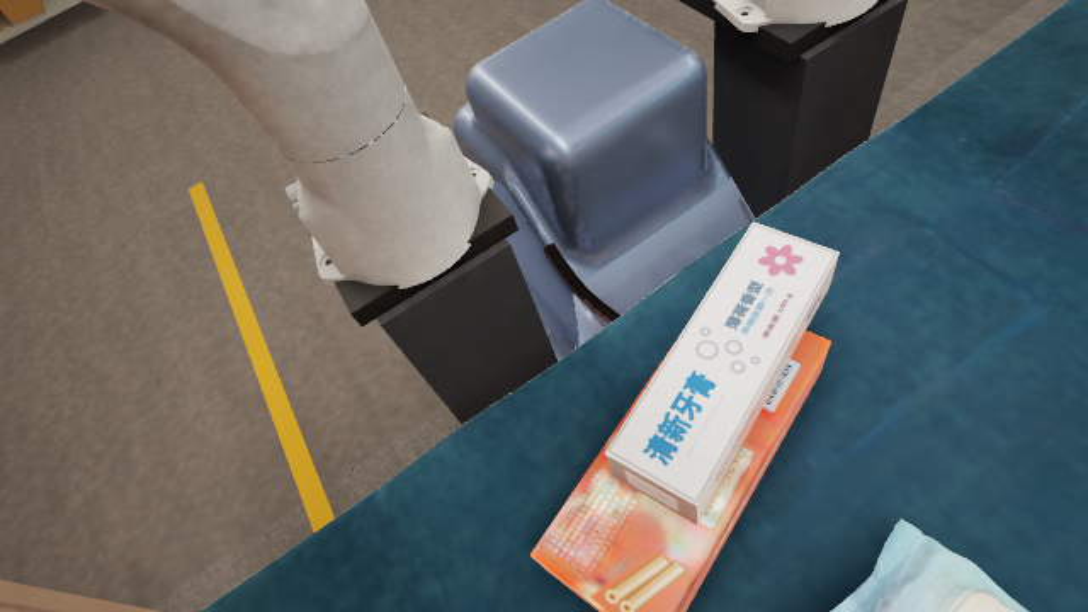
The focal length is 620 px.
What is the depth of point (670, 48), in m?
0.634
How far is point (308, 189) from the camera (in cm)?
48.9
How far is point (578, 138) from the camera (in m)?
0.601
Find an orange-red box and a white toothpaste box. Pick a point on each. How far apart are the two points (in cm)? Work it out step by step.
Orange-red box: at (617, 546), depth: about 36.7 cm
White toothpaste box: at (747, 334), depth: about 38.1 cm
Gap in the image plane: about 15.0 cm
Depth gap = 38.1 - 36.7 = 1.4 cm
Distance = sqrt(gap in the image plane^2 + depth gap^2) = sqrt(15.0^2 + 1.4^2) = 15.1 cm
